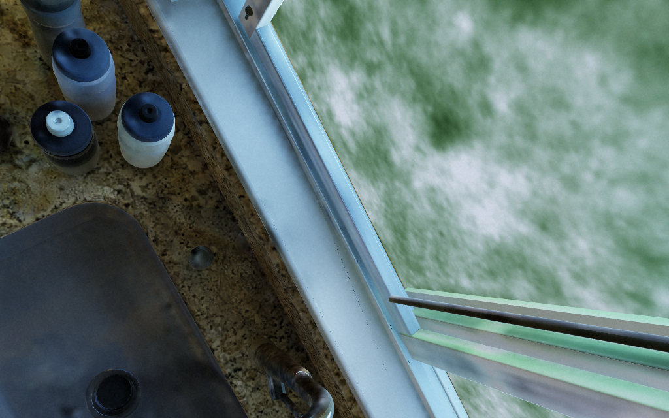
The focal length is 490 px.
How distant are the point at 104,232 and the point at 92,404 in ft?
1.15

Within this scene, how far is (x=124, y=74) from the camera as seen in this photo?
33.11 inches

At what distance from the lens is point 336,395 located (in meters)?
0.89

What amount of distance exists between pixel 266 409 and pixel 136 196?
44.2cm

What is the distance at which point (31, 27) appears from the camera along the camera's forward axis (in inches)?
26.48

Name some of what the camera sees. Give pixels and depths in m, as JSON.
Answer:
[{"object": "white bottle", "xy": [146, 120], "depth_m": 0.633}, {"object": "black water bottle", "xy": [56, 140], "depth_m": 0.610}]

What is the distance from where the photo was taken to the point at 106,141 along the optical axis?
0.82 metres

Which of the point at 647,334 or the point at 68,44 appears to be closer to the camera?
the point at 647,334

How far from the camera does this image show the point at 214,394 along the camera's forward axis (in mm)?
1088

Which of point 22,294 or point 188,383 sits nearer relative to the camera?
point 22,294

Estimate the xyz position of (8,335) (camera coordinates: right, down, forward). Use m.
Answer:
(-0.632, 0.245, 0.952)

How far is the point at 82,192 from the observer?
0.80 meters

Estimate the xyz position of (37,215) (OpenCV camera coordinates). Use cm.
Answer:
(-46.9, 1.0, 77.4)

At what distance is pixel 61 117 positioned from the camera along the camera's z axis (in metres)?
0.59

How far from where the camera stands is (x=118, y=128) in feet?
2.20

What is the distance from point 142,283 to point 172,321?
105 mm

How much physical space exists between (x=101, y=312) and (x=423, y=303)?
0.81 metres

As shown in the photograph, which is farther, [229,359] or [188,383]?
[188,383]
